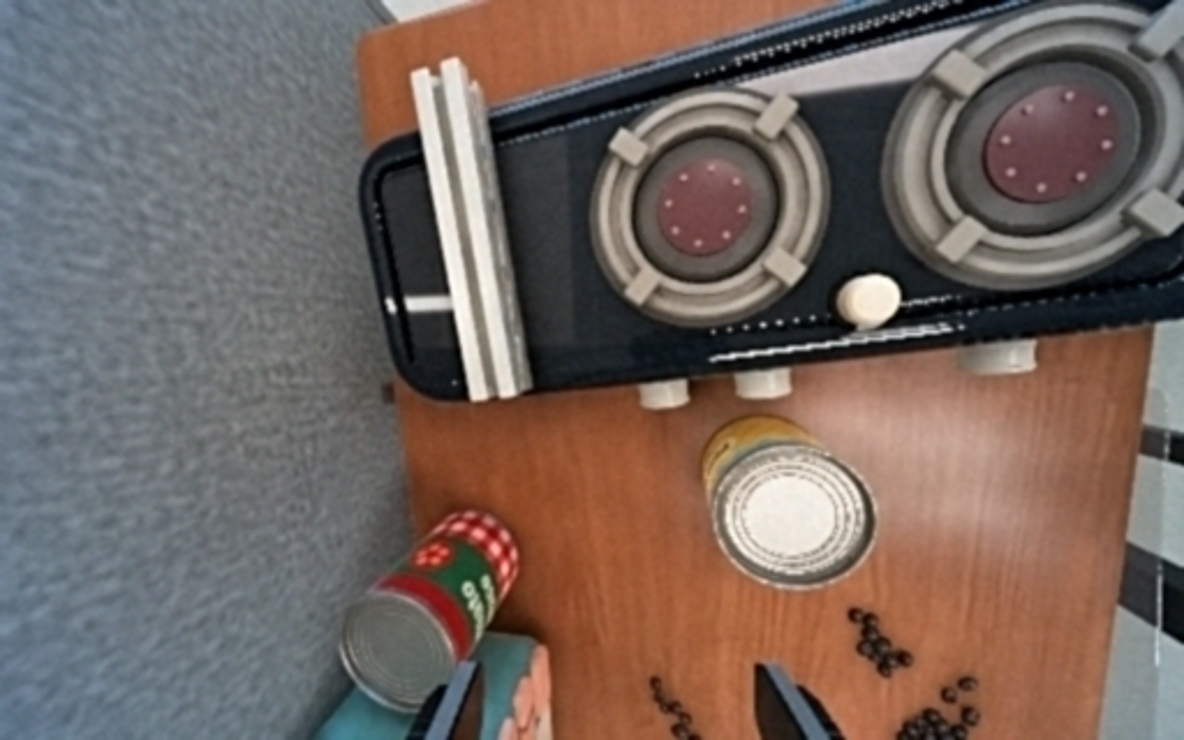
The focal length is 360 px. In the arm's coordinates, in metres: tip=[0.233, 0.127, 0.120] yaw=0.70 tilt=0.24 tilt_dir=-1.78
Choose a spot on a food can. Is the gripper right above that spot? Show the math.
Food can: at (428, 639)
Spot straight below the gripper: (639, 502)
Error right in the picture ≈ -0.099 m
Error up in the picture ≈ -0.041 m
Picture right, in the arm's axes = (cos(yaw), sin(yaw)) = (cos(0.70), sin(0.70)) = (0.765, 0.644)
Picture up, in the arm's axes = (-sin(yaw), cos(yaw)) = (-0.644, 0.765)
Move = error right · picture right + error up · picture up = -0.099 · (0.765, 0.644) + (-0.041) · (-0.644, 0.765) = (-0.049, -0.095) m
Target = tip + move = (0.233, 0.127) + (-0.049, -0.095) = (0.184, 0.032) m
Distance to move = √((-0.049)² + (-0.095)²) = 0.107 m
Lined up (within 0.02 m)? 0.107 ≥ 0.02, so no
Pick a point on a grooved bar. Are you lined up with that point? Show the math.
Grooved bar: at (454, 95)
Spot straight below the gripper: (639, 502)
Error right in the picture ≈ -0.071 m
Error up in the picture ≈ 0.203 m
Picture right, in the arm's axes = (cos(yaw), sin(yaw)) = (cos(0.70), sin(0.70)) = (0.765, 0.644)
Picture up, in the arm's axes = (-sin(yaw), cos(yaw)) = (-0.644, 0.765)
Move = error right · picture right + error up · picture up = -0.071 · (0.765, 0.644) + 0.203 · (-0.644, 0.765) = (-0.185, 0.110) m
Target = tip + move = (0.233, 0.127) + (-0.185, 0.110) = (0.048, 0.237) m
Distance to move = √((-0.185)² + 0.110²) = 0.215 m
Lined up (within 0.02 m)? 0.215 ≥ 0.02, so no
